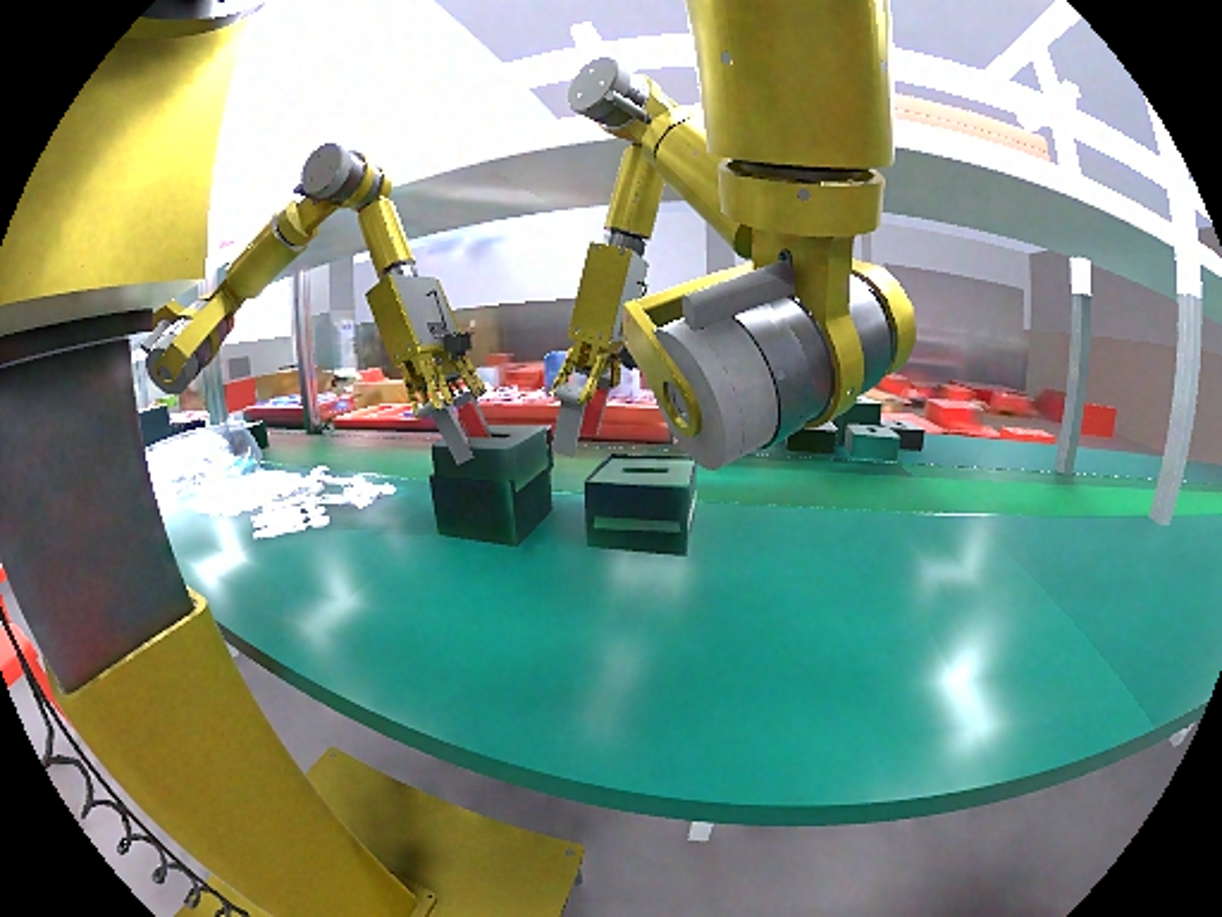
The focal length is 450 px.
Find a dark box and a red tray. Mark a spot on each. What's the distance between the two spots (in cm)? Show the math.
Dark box: at (483, 519), depth ≈ 46.9 cm
Red tray: at (368, 419), depth ≈ 113.8 cm
Gap across the image ≈ 58.0 cm
Depth gap = 113.8 - 46.9 = 66.9 cm
Straight-line distance = √(gap across the image² + depth gap²) = √(58.0² + 66.9²) = 88.5 cm
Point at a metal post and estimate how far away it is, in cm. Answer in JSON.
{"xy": [313, 402], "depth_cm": 113.0}
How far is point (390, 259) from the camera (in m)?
0.413
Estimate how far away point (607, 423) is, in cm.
94.1
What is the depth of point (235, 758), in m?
0.187
